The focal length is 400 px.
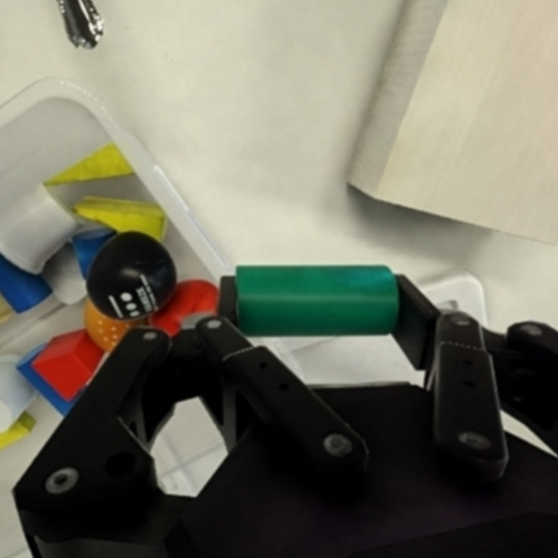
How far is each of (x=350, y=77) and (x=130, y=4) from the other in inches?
5.88

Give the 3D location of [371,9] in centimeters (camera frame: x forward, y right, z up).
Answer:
(26.4, 5.8, 17.5)

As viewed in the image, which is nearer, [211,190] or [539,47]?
[539,47]

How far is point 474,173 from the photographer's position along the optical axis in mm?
250

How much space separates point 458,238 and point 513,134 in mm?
107

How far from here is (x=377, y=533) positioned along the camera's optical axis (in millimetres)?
67

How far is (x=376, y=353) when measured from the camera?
1.187 feet

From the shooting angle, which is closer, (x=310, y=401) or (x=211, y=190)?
(x=310, y=401)

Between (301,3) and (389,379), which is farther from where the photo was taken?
(389,379)

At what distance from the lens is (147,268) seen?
23.9 cm

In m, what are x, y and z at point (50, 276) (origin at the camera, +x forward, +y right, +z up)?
(0.294, -0.175, 0.003)

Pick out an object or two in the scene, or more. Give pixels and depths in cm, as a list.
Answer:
- wooden box (535, 129): 24.4 cm
- white coffee pod (12, 232): 24.0 cm
- green cylinder (311, 308): 15.1 cm

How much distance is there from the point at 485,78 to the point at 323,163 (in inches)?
4.33

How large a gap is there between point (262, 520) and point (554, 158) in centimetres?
27.3

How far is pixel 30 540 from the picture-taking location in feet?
0.230

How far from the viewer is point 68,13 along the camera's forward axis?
0.617 feet

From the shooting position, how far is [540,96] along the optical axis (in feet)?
0.778

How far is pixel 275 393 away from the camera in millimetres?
87
